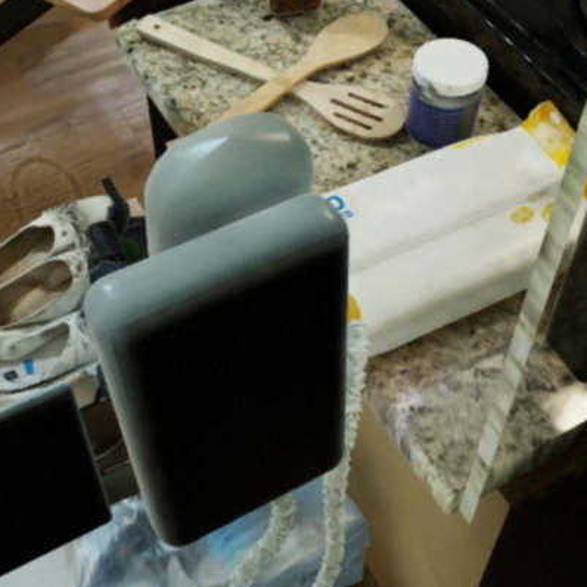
What distance separates the wooden slotted spatula seen at (x=320, y=95) from the camera? roughly 38.0 in
If I'm looking through this camera, how far away is the point at (x=68, y=415)? roughly 14.5 in
Estimate the depth separation of the point at (x=6, y=273) relative to the blue seasoning jar seen at (x=456, y=126). roughly 16.6 in
